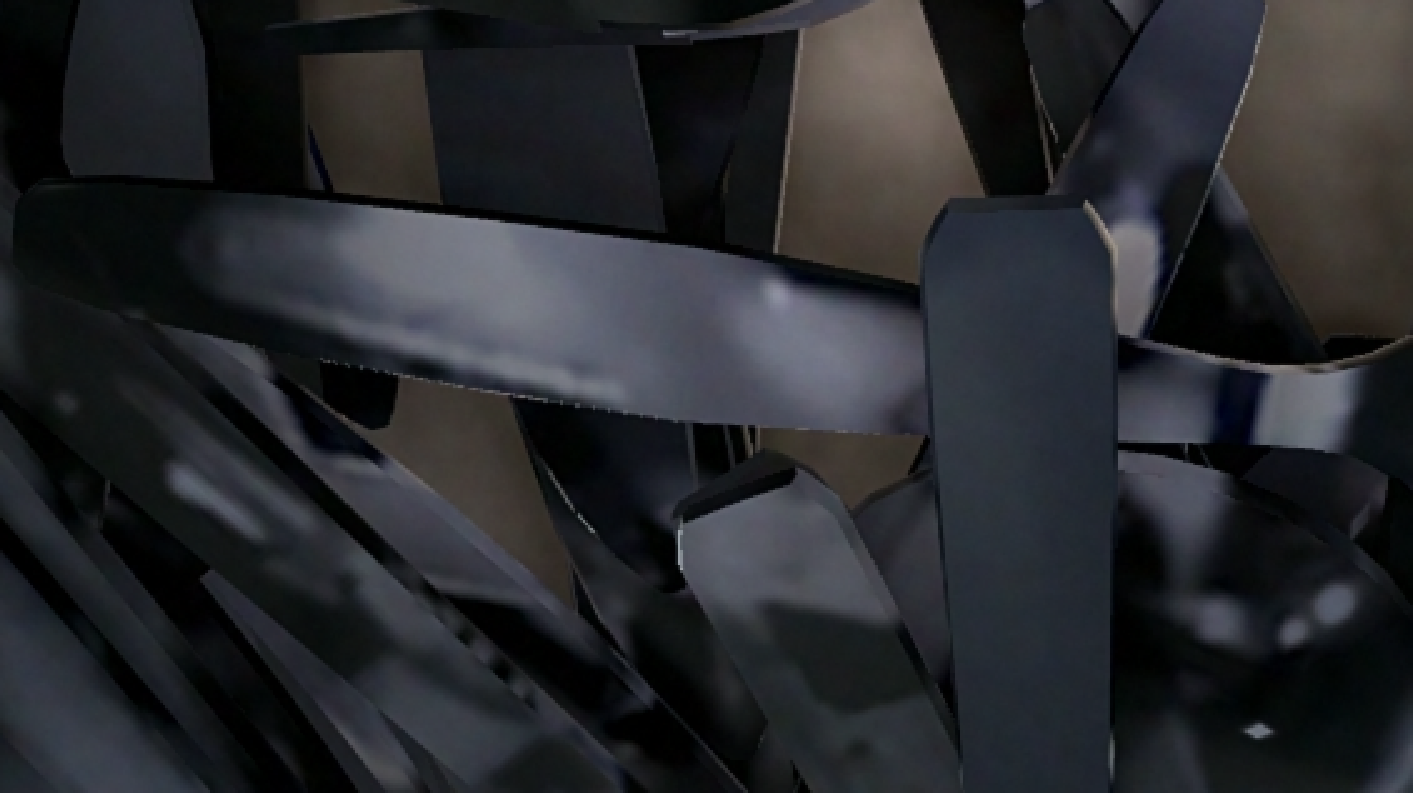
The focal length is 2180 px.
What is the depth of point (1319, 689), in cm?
16.9
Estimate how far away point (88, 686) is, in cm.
17.3
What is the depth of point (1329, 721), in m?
0.170
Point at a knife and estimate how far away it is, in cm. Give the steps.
Position in the image: (1049, 624)
Endpoints: (935, 505), (1117, 505)
Size in the image = 1117 - 935 = 182 px
Physical size ≈ 1.3 cm
Depth = focal length × physical size / size in the image = 2180 × 1.3 / 182 = 15.6 cm
